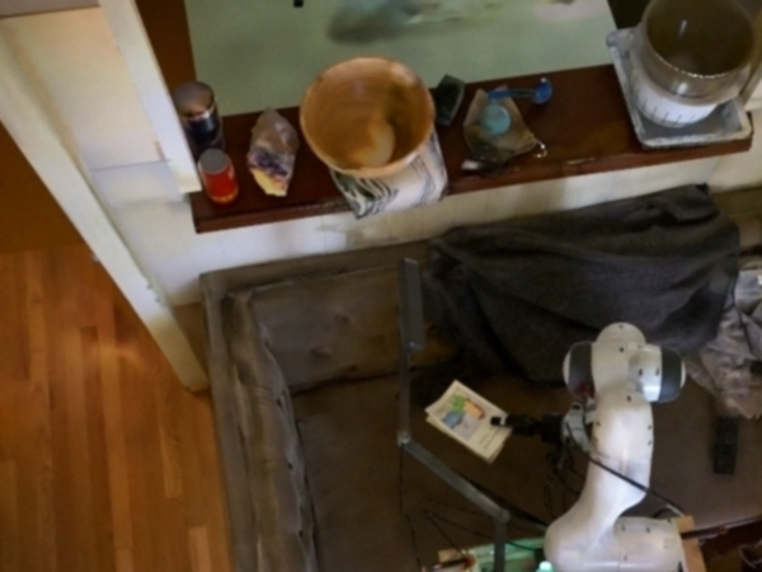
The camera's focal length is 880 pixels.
**Question:** Does the book measure wider than 10 cm across? Yes or no?
**Answer:** Yes.

**Question:** I need the length of the book.
**Answer:** 20 cm.

